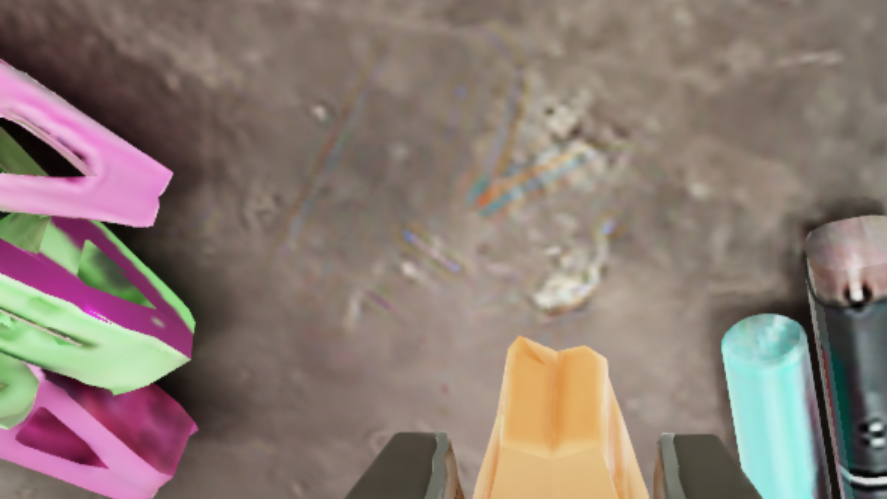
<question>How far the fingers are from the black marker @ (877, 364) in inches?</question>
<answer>2.8 in</answer>
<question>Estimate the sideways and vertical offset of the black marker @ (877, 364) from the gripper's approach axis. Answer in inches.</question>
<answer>right 1.6 in, down 1.1 in</answer>
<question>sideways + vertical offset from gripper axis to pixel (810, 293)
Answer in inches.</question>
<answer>right 1.3 in, down 0.8 in</answer>
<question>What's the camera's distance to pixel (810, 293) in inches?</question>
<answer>6.3 in</answer>
